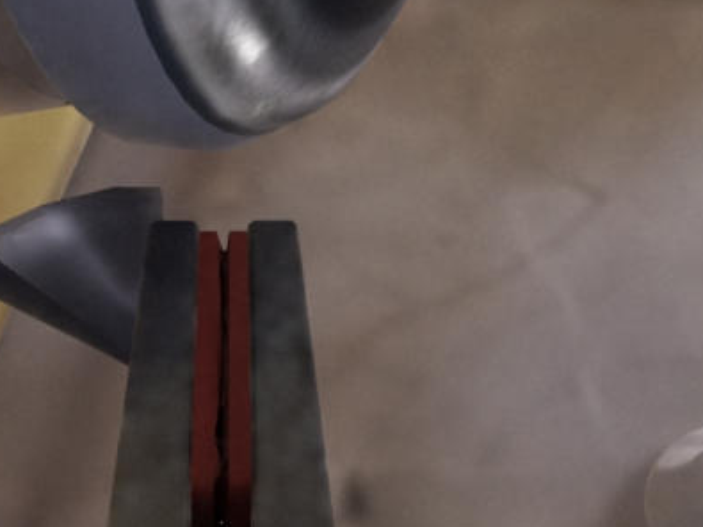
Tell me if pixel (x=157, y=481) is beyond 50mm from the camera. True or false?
True
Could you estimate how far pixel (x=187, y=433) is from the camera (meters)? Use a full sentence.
From where the picture was taken, pixel (x=187, y=433) is about 0.124m away.
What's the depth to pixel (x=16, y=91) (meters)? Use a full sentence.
The camera sees pixel (x=16, y=91) at a depth of 0.157m.
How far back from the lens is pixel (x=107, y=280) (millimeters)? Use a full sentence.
The estimated depth of pixel (x=107, y=280) from the camera is 170mm.
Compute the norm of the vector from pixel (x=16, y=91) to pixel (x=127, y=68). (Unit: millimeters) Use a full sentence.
Measured point to point, pixel (x=16, y=91) and pixel (x=127, y=68) are 21mm apart.
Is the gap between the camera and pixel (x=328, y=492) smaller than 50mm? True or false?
False
